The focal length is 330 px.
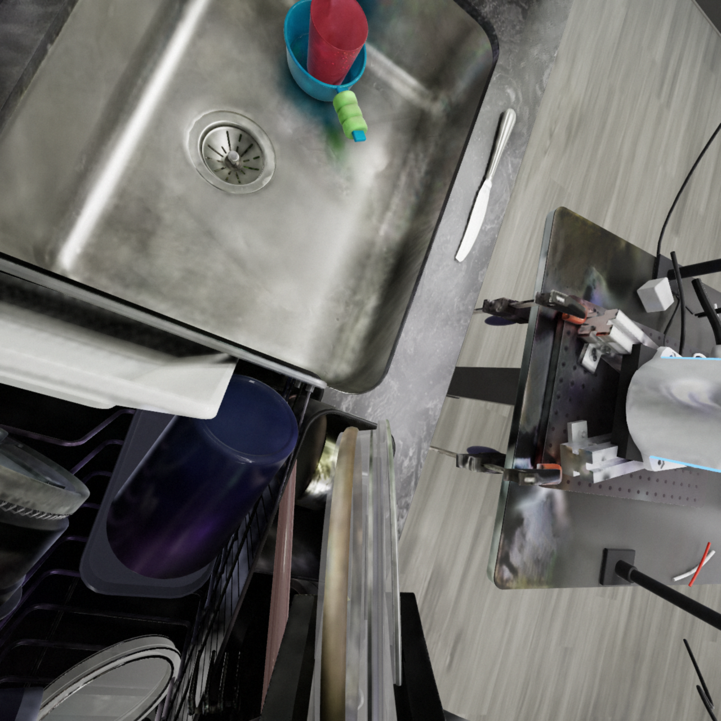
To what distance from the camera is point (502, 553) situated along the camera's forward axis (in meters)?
0.48

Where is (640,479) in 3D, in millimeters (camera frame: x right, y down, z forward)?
(494, 209, 580)

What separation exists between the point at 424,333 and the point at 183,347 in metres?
0.26

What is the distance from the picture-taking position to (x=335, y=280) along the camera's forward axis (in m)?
0.51

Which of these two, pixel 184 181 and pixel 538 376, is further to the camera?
pixel 538 376

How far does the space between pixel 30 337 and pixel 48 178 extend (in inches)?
12.80

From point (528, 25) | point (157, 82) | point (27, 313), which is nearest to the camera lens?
point (27, 313)

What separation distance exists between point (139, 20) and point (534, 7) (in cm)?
52.0

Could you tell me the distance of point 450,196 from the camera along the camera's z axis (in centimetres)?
41.3

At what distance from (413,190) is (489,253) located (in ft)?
0.65

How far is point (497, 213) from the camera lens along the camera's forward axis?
1.440ft

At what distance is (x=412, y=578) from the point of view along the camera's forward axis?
137.4cm

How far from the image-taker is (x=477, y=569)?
1.49 metres

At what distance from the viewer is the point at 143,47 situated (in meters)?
0.40

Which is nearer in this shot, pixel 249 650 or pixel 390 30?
pixel 249 650

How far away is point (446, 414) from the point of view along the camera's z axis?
4.728ft

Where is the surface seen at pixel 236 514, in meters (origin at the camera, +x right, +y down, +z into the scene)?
(-0.067, 0.083, 0.176)
